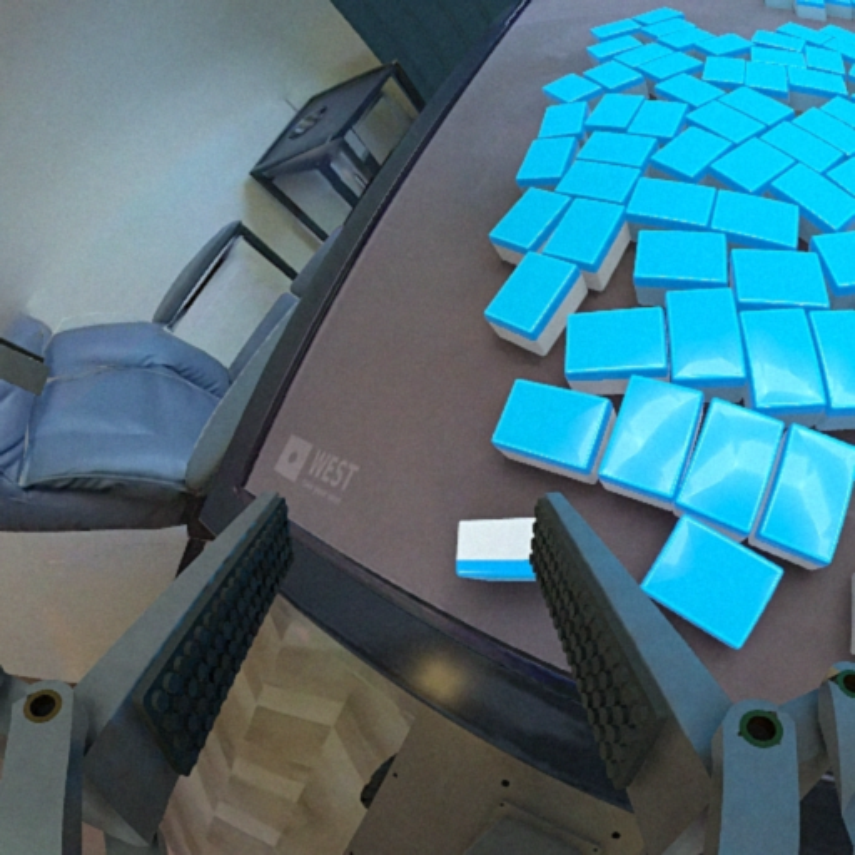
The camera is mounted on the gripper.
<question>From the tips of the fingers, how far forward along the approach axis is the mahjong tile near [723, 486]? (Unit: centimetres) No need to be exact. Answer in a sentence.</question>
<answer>Along the tool axis, the mahjong tile near [723, 486] sits beyond the tool tip by 3 centimetres.</answer>
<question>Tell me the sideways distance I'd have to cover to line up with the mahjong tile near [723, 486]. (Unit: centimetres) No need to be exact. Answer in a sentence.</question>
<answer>The arm's lateral step to align the jaws with the mahjong tile near [723, 486] is 12 centimetres right.</answer>
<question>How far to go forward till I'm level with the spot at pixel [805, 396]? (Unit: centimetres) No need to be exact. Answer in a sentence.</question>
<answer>Counting only the direction the gripper points, the spot at pixel [805, 396] is ahead of the jaw tips by 3 centimetres.</answer>
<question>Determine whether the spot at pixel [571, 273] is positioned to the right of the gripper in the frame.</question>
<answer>Yep</answer>
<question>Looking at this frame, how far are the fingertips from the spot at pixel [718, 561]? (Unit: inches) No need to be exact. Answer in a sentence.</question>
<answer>The spot at pixel [718, 561] lies roughly 5 inches from the fingertips.</answer>
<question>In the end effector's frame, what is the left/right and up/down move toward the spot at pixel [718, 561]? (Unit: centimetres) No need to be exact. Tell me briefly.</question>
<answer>Go 12 centimetres right and 3 centimetres down.</answer>
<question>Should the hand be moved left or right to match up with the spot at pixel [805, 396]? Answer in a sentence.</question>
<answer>For alignment with the spot at pixel [805, 396], the direction of travel is right.</answer>
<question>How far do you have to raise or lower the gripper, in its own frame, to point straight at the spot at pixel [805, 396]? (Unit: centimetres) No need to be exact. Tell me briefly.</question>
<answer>Move the gripper 3 centimetres up.</answer>
